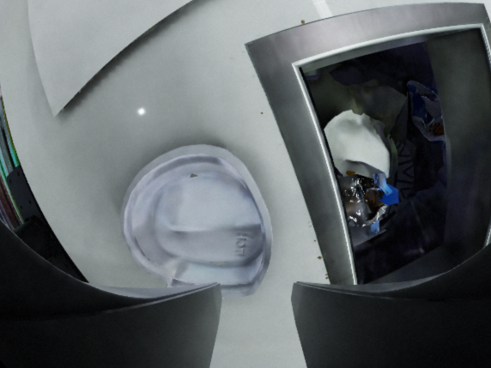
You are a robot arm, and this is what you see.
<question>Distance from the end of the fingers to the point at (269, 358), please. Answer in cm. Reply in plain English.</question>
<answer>The gap is 17 cm.</answer>
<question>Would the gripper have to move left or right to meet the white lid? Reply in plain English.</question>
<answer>The white lid? left.</answer>
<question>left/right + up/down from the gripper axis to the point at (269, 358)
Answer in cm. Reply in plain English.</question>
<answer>Shift 2 cm to the right and 16 cm down.</answer>
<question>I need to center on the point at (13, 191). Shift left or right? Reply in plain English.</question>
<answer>The point at (13, 191)? left.</answer>
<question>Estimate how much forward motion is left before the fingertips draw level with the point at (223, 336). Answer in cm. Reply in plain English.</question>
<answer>I'd say 4 cm.</answer>
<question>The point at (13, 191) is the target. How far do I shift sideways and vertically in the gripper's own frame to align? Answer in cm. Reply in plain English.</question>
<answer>The sideways and vertical offset from the gripper's axis to the point at (13, 191) is 34 cm to the left and 1 cm down.</answer>
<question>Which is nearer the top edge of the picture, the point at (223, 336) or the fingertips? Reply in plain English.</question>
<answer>The fingertips are closer to the top edge than the point at (223, 336).</answer>
